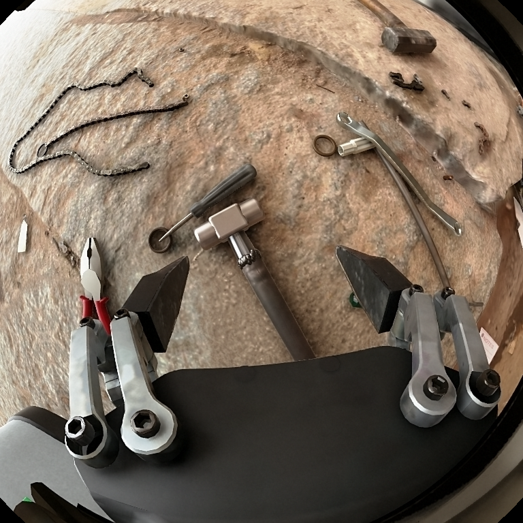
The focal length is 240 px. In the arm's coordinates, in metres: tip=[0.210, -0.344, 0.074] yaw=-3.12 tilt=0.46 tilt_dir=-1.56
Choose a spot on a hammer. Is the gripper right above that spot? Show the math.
Hammer: at (248, 215)
Where the gripper would land: (258, 255)
Error right in the image ≈ -0.007 m
Error up in the image ≈ 0.043 m
Image right, in the arm's axes = (cos(yaw), sin(yaw)) = (cos(-3.12), sin(-3.12)) = (-1.000, -0.022)
Image up, in the arm's axes = (-sin(yaw), cos(yaw)) = (0.022, -1.000)
Move = error right · image right + error up · image up = -0.007 · (-1.000, -0.022) + 0.043 · (0.022, -1.000) = (0.008, -0.043) m
Target = tip + move = (0.210, -0.344) + (0.008, -0.043) = (0.218, -0.387) m
Distance to move = √(0.008² + (-0.043)²) = 0.044 m
Lined up (within 0.02 m)? 0.044 ≥ 0.02, so no
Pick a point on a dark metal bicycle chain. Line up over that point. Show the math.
Dark metal bicycle chain: at (137, 167)
Where the gripper would land: (258, 255)
Error right in the image ≈ -0.149 m
Error up in the image ≈ 0.127 m
Image right, in the arm's axes = (cos(yaw), sin(yaw)) = (cos(-3.12), sin(-3.12)) = (-1.000, -0.022)
Image up, in the arm's axes = (-sin(yaw), cos(yaw)) = (0.022, -1.000)
Move = error right · image right + error up · image up = -0.149 · (-1.000, -0.022) + 0.127 · (0.022, -1.000) = (0.152, -0.124) m
Target = tip + move = (0.210, -0.344) + (0.152, -0.124) = (0.362, -0.468) m
Distance to move = √(0.152² + (-0.124)²) = 0.196 m
Lined up before moving (within 0.02 m)? 0.196 ≥ 0.02, so no
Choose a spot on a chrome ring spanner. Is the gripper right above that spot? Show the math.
Chrome ring spanner: at (437, 212)
Where the gripper would land: (258, 255)
Error right in the image ≈ 0.270 m
Error up in the image ≈ 0.045 m
Image right, in the arm's axes = (cos(yaw), sin(yaw)) = (cos(-3.12), sin(-3.12)) = (-1.000, -0.022)
Image up, in the arm's axes = (-sin(yaw), cos(yaw)) = (0.022, -1.000)
Move = error right · image right + error up · image up = 0.270 · (-1.000, -0.022) + 0.045 · (0.022, -1.000) = (-0.269, -0.051) m
Target = tip + move = (0.210, -0.344) + (-0.269, -0.051) = (-0.059, -0.395) m
Distance to move = √((-0.269)² + (-0.051)²) = 0.274 m
Lined up (within 0.02 m)? 0.274 ≥ 0.02, so no
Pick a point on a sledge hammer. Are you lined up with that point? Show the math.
Sledge hammer: at (403, 43)
Where the gripper would land: (258, 255)
Error right in the image ≈ 0.252 m
Error up in the image ≈ 0.321 m
Image right, in the arm's axes = (cos(yaw), sin(yaw)) = (cos(-3.12), sin(-3.12)) = (-1.000, -0.022)
Image up, in the arm's axes = (-sin(yaw), cos(yaw)) = (0.022, -1.000)
Move = error right · image right + error up · image up = 0.252 · (-1.000, -0.022) + 0.321 · (0.022, -1.000) = (-0.245, -0.327) m
Target = tip + move = (0.210, -0.344) + (-0.245, -0.327) = (-0.035, -0.671) m
Distance to move = √((-0.245)² + (-0.327)²) = 0.409 m
Lined up (within 0.02 m)? 0.409 ≥ 0.02, so no
